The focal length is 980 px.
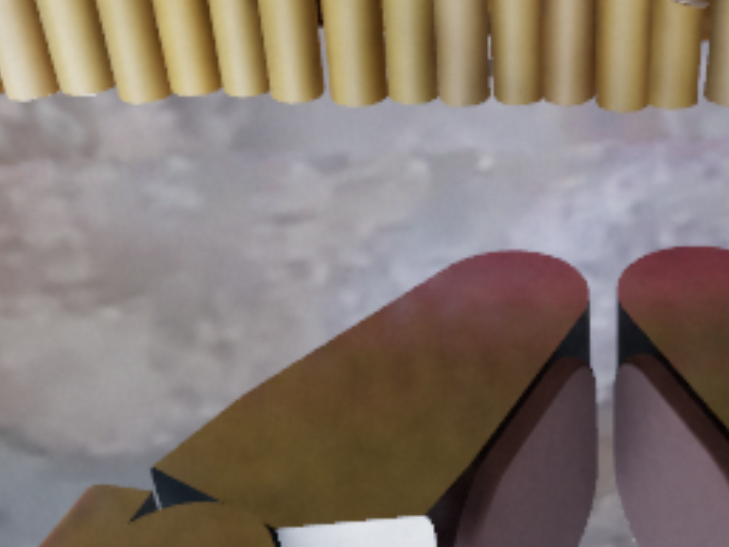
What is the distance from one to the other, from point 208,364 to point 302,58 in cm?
48.6

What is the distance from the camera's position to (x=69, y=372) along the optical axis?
2.052 ft

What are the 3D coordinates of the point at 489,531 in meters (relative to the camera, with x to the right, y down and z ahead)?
(0.013, 0.026, 0.099)

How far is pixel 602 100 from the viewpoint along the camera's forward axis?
0.121 metres

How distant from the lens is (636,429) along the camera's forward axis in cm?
11.4

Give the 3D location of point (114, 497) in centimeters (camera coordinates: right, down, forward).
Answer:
(-2.2, 2.1, 10.0)

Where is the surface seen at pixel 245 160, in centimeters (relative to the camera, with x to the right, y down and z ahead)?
(-5.7, -5.9, 51.8)

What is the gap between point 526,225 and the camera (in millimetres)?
504

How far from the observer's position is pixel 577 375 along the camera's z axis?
0.111 meters

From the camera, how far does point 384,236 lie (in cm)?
52.6

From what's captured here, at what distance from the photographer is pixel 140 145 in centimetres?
52.7

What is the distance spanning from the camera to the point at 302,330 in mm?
573

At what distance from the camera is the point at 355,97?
0.128 meters
